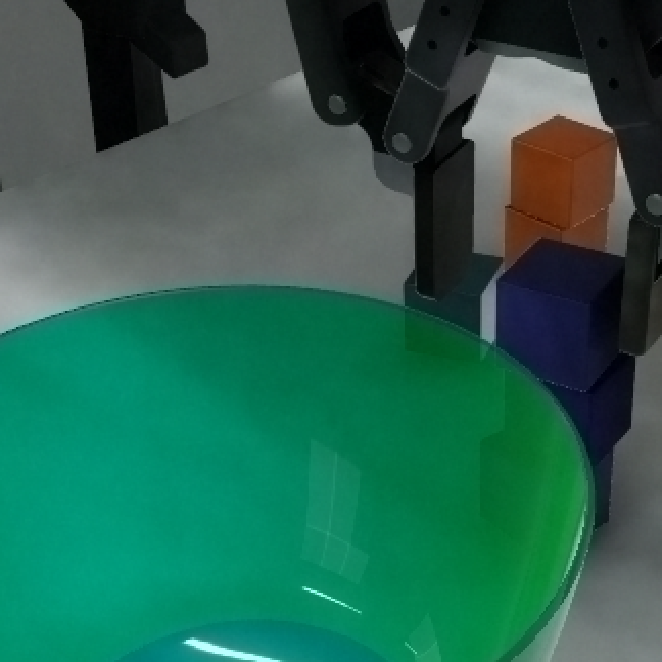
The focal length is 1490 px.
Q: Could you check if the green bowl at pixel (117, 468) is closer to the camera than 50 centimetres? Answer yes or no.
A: yes
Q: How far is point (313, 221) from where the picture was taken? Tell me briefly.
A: The camera is separated from point (313, 221) by 55.7 centimetres.
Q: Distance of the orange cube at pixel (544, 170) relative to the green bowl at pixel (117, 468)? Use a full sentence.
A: The green bowl at pixel (117, 468) and the orange cube at pixel (544, 170) sit about 19.3 centimetres from each other.
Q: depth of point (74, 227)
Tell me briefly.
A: The camera depth at point (74, 227) is 56.1 centimetres.
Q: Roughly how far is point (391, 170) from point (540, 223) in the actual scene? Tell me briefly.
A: The estimated distance from point (540, 223) to point (391, 170) is 13.5 centimetres.
